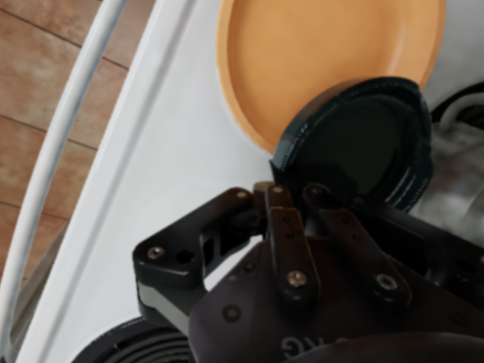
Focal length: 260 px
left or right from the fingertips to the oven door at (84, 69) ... Left
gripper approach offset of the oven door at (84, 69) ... 11 centimetres
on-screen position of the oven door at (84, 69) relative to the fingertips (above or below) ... Above
